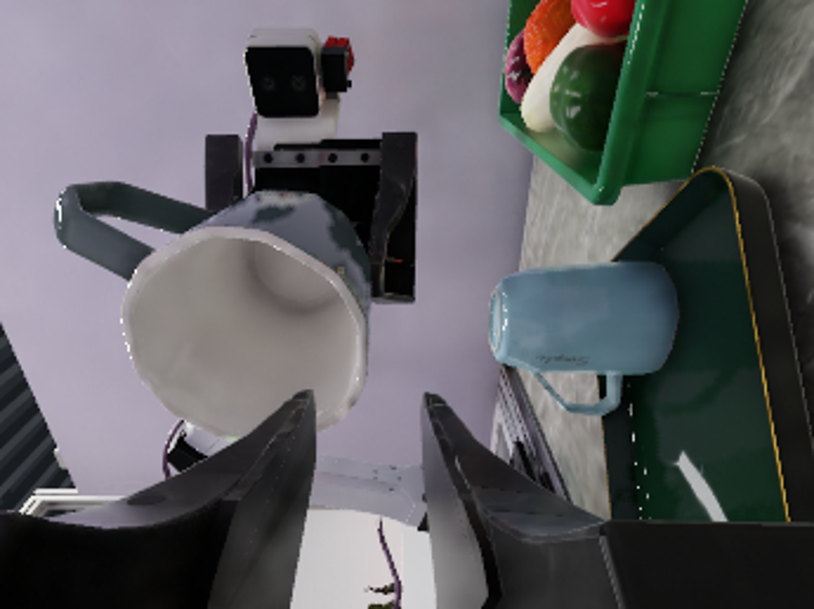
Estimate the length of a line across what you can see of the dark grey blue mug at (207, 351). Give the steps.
Actual size ≈ 7.8 cm
Opposite edges: (204, 429), (215, 212)
Apparent size = √((215 − 204)² + (429 − 212)²) = 217 px
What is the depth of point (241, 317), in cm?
24.9
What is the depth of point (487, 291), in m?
0.811
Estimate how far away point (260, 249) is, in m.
0.256
